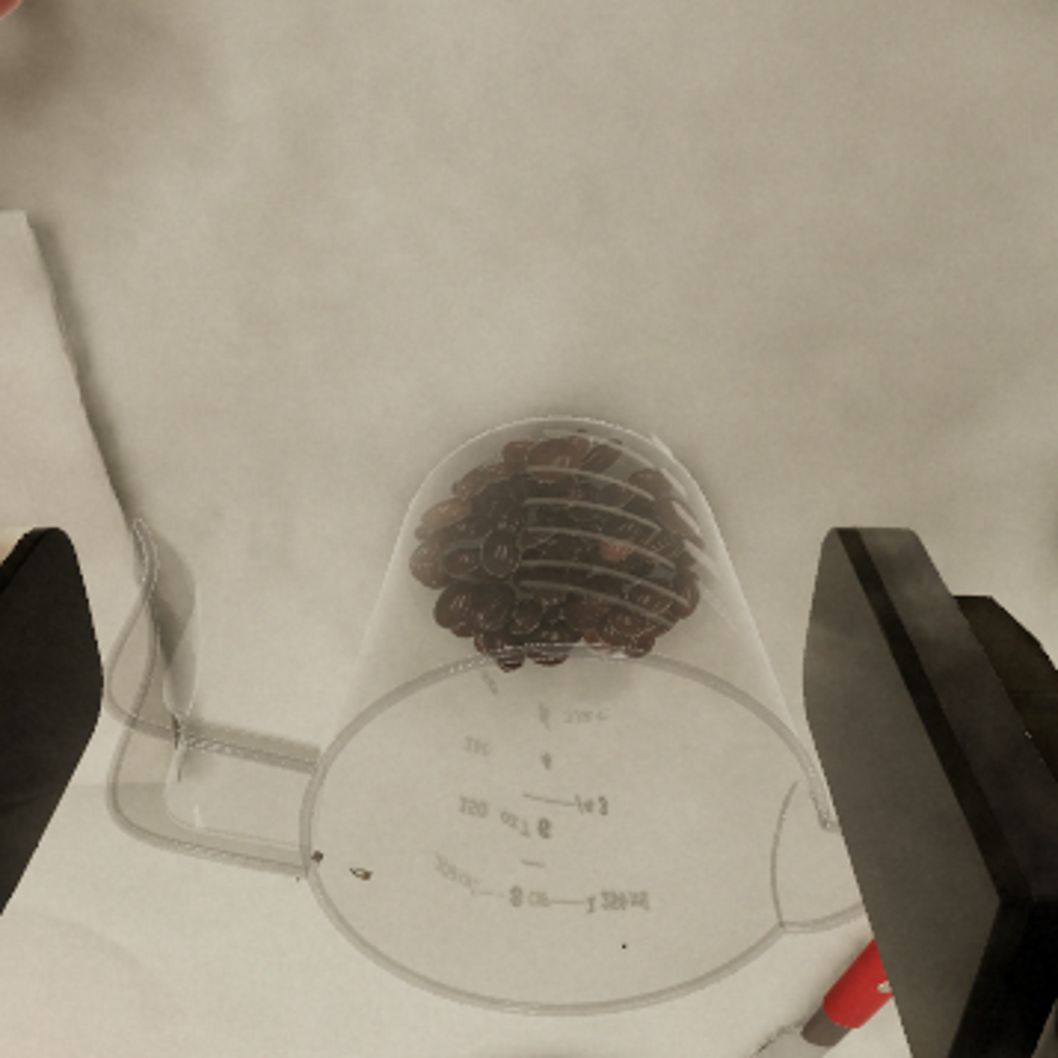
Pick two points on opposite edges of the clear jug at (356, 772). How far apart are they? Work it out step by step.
True size ~ 10.4 cm
Edge pixels: (124, 832), (770, 666)
Apparent size = sqrt((770 - 124)**2 + (832 - 666)**2) = 667 px
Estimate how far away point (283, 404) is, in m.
0.218
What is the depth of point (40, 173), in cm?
19.4
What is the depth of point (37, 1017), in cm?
31.9
